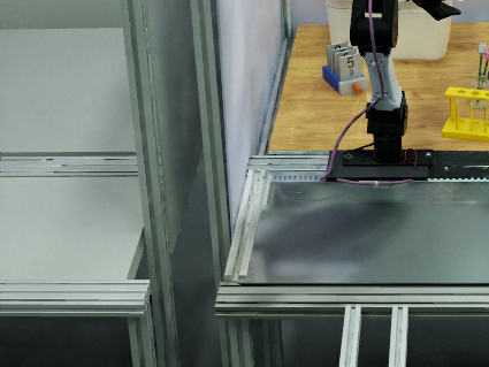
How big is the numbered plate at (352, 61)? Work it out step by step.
Physical size ≈ 5.5 cm
Edge pixels: (339, 68), (361, 66)
Apparent size = √((361 - 339)² + (68 - 66)²) = 22 px
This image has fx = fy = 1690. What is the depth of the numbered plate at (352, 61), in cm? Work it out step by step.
Distance from the camera = focal length × physical size / apparent size = 1690 × 5.5 / 22 = 422.5 cm
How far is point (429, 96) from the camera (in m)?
4.04
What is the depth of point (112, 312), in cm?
330.4
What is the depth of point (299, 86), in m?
4.13
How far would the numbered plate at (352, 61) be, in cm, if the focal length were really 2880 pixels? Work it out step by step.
Distance from the camera = focal length × physical size / apparent size = 2880 × 5.5 / 22 = 720.0 cm
